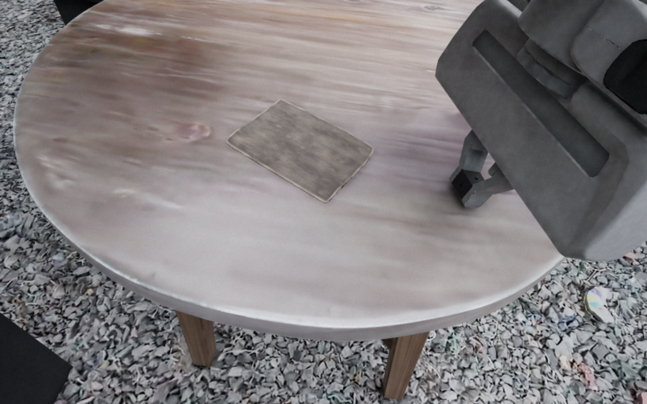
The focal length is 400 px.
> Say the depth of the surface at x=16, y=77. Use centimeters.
Roughly 134.5cm.
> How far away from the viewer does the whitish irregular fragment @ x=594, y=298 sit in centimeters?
Roughly 84.8cm.
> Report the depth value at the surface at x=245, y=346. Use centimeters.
Roughly 76.7cm.
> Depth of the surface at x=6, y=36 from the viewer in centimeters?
Roughly 152.4cm.
